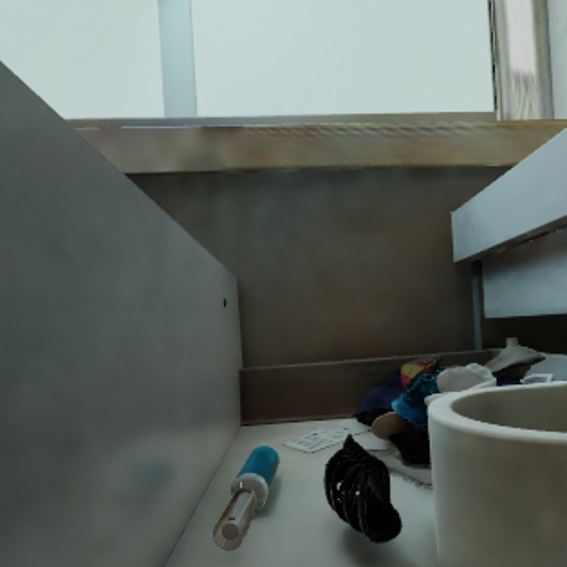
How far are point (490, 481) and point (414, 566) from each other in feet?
0.223

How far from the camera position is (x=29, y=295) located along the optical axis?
0.120 metres

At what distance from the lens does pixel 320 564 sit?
176mm

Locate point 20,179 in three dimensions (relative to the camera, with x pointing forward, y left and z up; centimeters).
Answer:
(12.4, 6.9, 2.5)

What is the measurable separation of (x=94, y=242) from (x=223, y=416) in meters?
0.254

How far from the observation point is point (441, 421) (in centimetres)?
15.9

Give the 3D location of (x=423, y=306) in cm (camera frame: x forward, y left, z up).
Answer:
(54.9, -20.3, -3.9)

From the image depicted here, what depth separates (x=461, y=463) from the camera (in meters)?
0.145

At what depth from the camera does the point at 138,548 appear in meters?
0.166

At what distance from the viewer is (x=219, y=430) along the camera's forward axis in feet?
1.154

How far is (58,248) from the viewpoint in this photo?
13.8cm

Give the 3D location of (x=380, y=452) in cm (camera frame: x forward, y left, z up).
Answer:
(31.6, -8.4, -14.4)

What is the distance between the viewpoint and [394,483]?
262 mm

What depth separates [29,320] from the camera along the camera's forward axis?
11.9 centimetres

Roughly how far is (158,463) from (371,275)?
416 millimetres
